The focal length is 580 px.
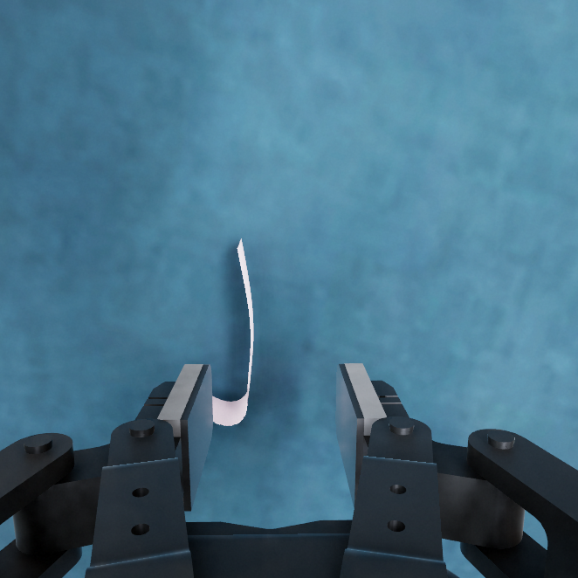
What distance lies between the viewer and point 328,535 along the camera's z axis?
0.09m

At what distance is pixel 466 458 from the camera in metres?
0.11

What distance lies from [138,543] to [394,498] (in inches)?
1.43

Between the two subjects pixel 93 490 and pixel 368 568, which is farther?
pixel 93 490

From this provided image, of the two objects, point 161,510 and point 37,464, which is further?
point 37,464

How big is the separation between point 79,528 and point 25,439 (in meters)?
0.02

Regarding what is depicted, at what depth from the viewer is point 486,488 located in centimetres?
10.8

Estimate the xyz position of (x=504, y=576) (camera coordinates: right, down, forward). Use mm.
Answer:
(39, 52, 104)

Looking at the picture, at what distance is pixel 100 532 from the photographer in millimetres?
78

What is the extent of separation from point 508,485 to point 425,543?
34 mm

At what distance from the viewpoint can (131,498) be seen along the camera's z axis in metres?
0.09

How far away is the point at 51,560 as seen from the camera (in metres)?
0.11

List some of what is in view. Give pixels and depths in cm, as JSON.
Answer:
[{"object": "small pink strip", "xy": [225, 409], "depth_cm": 20.5}]

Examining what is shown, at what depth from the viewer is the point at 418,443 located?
111 mm

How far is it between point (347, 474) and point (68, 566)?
0.06m

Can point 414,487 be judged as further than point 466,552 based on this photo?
No

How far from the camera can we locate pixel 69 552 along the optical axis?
111 mm

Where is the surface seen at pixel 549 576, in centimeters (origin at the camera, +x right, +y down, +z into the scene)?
(4.3, 4.7, 9.4)
